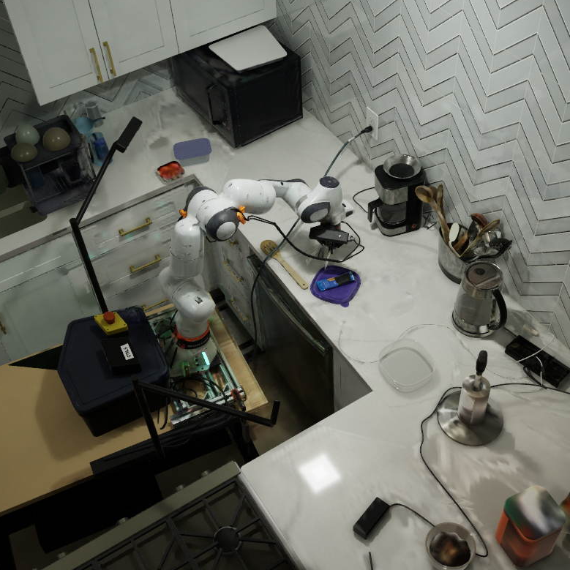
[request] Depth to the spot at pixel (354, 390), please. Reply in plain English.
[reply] In this image, the depth of the spot at pixel (354, 390) is roughly 9.3 feet.
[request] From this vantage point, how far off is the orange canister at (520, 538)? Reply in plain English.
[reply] In camera coordinates, the orange canister at (520, 538) has a depth of 6.9 feet.
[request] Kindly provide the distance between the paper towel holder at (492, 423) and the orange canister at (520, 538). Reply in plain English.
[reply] A string stretched from the paper towel holder at (492, 423) to the orange canister at (520, 538) would measure 1.5 feet.
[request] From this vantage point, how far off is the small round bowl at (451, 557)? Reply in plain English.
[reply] The camera is separated from the small round bowl at (451, 557) by 7.2 feet.
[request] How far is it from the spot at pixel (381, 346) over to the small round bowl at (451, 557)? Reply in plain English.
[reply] The direct distance between the spot at pixel (381, 346) and the small round bowl at (451, 557) works out to 2.5 feet.
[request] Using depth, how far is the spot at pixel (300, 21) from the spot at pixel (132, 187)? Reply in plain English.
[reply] The spot at pixel (300, 21) and the spot at pixel (132, 187) are 3.3 feet apart.
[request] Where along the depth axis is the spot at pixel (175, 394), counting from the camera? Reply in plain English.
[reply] The spot at pixel (175, 394) is at a depth of 7.5 feet.
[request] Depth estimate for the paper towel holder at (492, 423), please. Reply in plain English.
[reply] The camera depth at the paper towel holder at (492, 423) is 8.2 feet.
